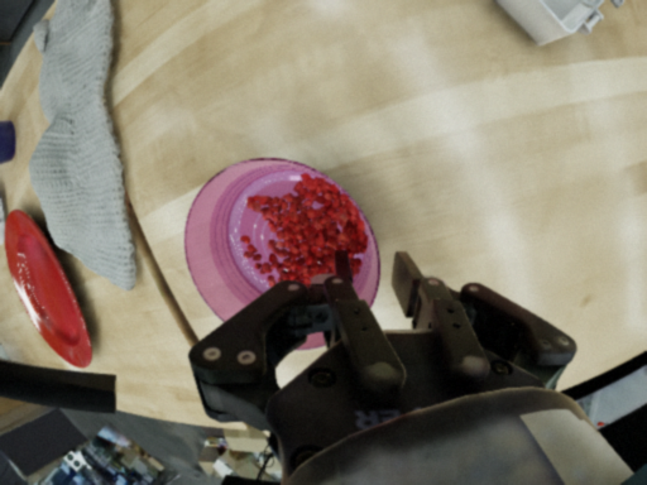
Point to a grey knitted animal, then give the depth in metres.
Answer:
[80, 42], 0.168 metres

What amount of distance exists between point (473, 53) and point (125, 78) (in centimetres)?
26.6

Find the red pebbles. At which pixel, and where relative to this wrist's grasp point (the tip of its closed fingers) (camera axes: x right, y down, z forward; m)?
(320,182), offset (-0.028, -0.050, 0.004)

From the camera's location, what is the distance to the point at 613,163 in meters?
0.137

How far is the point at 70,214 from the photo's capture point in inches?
9.19

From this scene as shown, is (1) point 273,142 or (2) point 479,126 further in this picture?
(1) point 273,142

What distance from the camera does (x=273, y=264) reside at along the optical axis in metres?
0.198

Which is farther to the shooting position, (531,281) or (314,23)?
(531,281)

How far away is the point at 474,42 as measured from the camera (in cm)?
13.8

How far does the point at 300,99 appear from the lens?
0.569 feet

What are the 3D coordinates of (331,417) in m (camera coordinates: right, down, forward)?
(0.002, 0.041, 0.062)

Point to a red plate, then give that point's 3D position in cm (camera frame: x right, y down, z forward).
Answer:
(41, 296), at (-46.8, 8.9, 33.3)

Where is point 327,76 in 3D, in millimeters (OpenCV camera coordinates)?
(3, -103, 165)

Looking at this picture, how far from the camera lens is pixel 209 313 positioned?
0.248m

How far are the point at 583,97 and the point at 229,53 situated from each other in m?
0.244

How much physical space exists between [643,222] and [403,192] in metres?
0.212

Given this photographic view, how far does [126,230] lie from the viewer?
0.227m

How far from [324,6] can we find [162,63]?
13.0 cm

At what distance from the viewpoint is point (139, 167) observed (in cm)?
21.4
